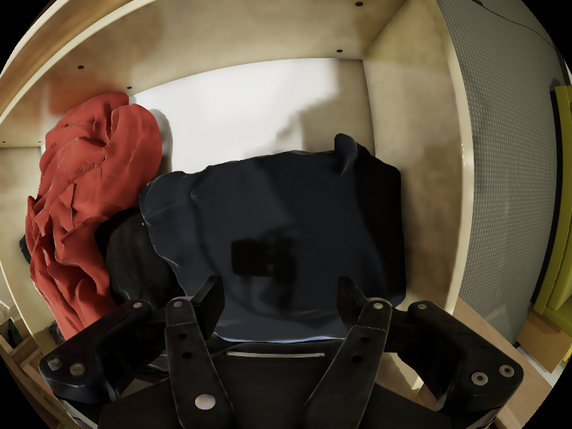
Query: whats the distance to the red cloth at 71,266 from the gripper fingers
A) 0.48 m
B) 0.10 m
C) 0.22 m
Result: C) 0.22 m
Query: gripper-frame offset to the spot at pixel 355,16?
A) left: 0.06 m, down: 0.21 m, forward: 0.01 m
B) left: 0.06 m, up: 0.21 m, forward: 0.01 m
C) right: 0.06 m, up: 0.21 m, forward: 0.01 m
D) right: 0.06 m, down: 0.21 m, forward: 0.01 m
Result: C) right: 0.06 m, up: 0.21 m, forward: 0.01 m
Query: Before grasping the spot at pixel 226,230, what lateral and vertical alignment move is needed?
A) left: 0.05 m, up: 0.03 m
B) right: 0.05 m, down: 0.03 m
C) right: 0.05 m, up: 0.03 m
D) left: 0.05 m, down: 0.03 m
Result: A) left: 0.05 m, up: 0.03 m
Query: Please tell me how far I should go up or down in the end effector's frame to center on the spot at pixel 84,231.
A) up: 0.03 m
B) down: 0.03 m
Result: A) up: 0.03 m
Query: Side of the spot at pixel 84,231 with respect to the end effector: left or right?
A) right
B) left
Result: B) left
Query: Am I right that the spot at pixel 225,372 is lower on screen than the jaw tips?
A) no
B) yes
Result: B) yes
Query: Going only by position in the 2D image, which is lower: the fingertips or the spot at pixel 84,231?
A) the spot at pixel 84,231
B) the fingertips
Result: B) the fingertips
